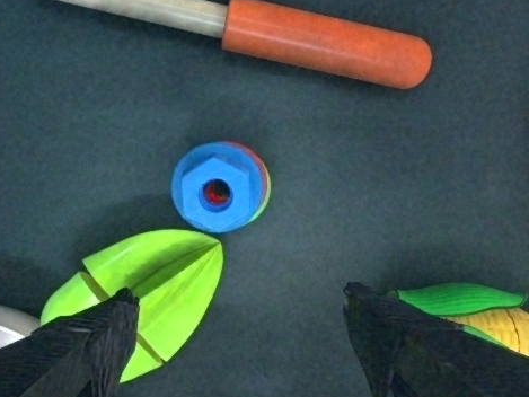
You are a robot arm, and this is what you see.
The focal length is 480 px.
### Please report the distance between the lens and the orange screwdriver at (249, 28). (Unit: metres) Answer in JSON.
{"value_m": 0.17}

### to reach the surface at (114, 70) the gripper should move how much each direction in its frame
(Unit: metres) Answer in JSON. Positive means right and up and forward.
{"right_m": -0.05, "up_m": 0.04, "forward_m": 0.10}

### What's the fingertip-to-target distance if the target is the surface at (517, 173), in metres? Answer in JSON.
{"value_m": 0.15}

### What advance is still needed to bring the fingertips level with the surface at (255, 249), in metres? Answer in JSON.
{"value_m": 0.08}

